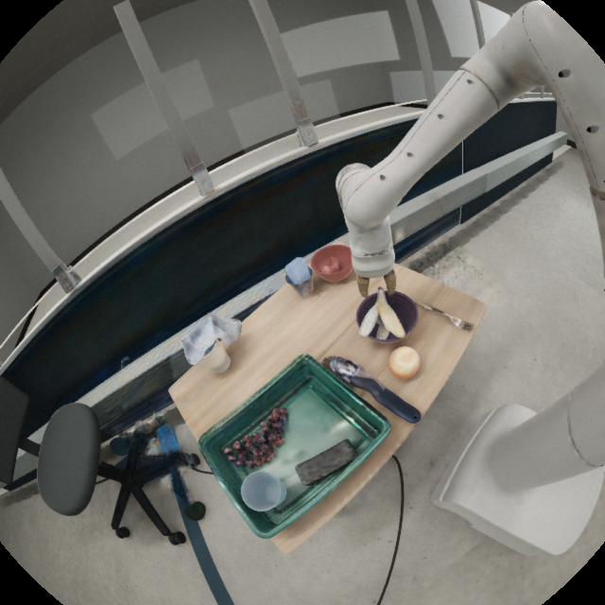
the spot at (386, 260) depth estimate = 493 mm
nearest pick (the dark eraser @ (341, 450), the dark handled brush @ (344, 371)) = the dark eraser
the office chair @ (77, 463) observed depth = 538 mm
the banana peel @ (390, 319) depth = 613 mm
sensor-to-crumpled grey sheet @ (213, 325) distance = 692 mm
the spot at (404, 188) observed depth = 348 mm
